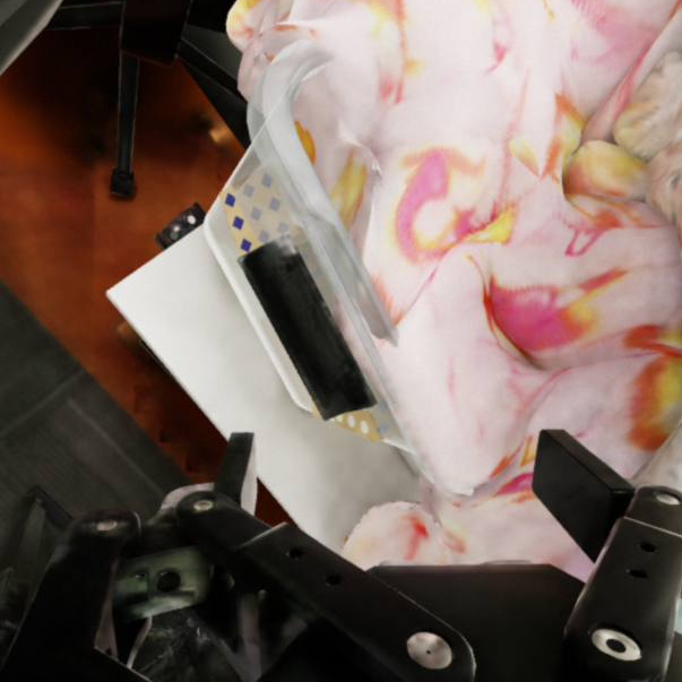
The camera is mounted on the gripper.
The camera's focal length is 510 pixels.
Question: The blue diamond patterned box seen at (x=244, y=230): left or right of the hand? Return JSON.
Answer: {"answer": "left"}

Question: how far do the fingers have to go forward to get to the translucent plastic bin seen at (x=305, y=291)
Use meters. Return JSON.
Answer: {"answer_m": 0.153}

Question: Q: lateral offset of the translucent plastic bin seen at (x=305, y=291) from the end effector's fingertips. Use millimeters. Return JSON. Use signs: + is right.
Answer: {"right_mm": -24}

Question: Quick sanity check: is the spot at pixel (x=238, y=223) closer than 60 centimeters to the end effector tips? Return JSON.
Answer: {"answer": true}

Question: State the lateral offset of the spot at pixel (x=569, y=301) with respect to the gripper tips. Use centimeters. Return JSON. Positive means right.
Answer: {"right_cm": 12.0}

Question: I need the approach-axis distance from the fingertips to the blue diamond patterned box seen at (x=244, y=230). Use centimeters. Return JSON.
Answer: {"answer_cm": 25.0}

